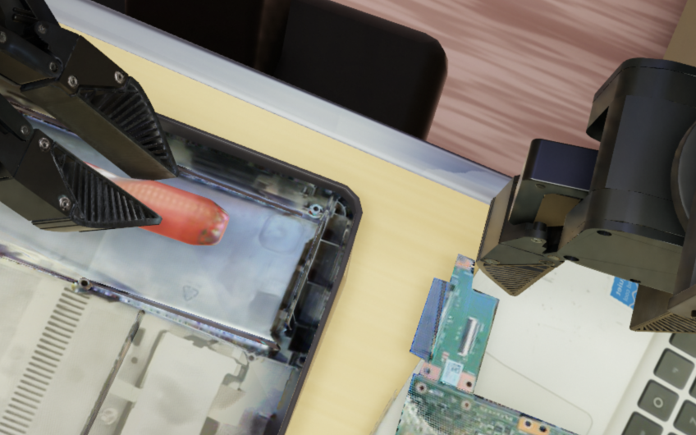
Prompt: I'd like the distance from the camera to the surface at (309, 250). Report lengths in m.
Response: 0.586 m

Prompt: How far is the surface at (450, 408) from where the picture was taken? Report lengths in m.
Response: 0.554 m

Prompt: Could you figure out which of the surface at (572, 242) and the surface at (20, 344) is farther away?
Response: the surface at (20, 344)

